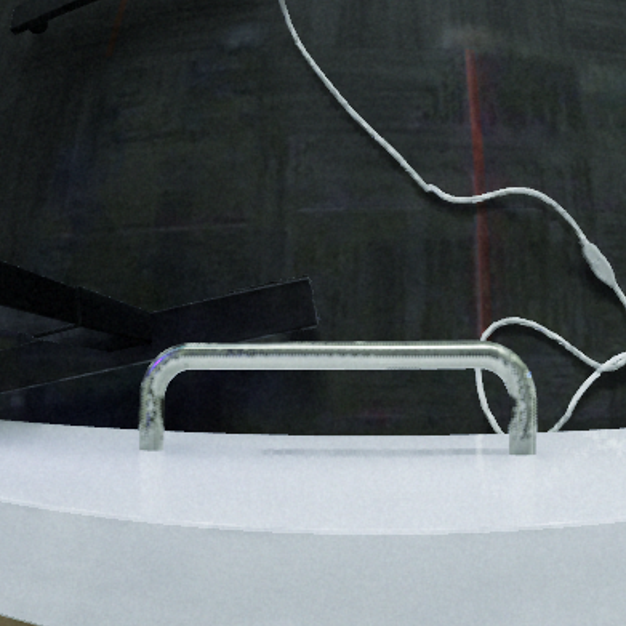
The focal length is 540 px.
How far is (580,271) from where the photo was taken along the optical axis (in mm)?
842

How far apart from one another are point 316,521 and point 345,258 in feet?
2.778

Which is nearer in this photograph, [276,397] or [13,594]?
[13,594]

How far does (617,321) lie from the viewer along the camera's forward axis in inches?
32.26

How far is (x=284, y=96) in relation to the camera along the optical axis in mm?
967

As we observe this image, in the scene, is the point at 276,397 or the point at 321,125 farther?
the point at 321,125

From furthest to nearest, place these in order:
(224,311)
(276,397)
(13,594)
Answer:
1. (276,397)
2. (224,311)
3. (13,594)

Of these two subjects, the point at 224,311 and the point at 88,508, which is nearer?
the point at 88,508

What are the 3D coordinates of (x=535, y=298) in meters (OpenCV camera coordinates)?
(0.370, -0.026, 0.846)

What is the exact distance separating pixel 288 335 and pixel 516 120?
22.25 inches

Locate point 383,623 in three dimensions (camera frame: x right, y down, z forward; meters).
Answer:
(0.008, 0.037, 0.056)

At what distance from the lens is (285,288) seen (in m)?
0.817

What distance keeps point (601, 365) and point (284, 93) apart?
0.751 meters

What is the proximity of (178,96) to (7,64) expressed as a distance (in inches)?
21.03

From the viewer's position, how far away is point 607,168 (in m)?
0.862

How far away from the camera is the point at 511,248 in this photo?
0.864m

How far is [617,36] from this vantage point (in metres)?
0.901

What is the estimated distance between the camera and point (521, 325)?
0.842m

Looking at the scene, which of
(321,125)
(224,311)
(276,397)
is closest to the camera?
(224,311)

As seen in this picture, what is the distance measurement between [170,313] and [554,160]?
0.713m

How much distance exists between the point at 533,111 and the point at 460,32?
222mm

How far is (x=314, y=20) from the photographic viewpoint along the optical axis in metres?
0.989

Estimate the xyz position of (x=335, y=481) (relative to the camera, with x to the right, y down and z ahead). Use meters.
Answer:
(0.004, 0.031, 0.096)
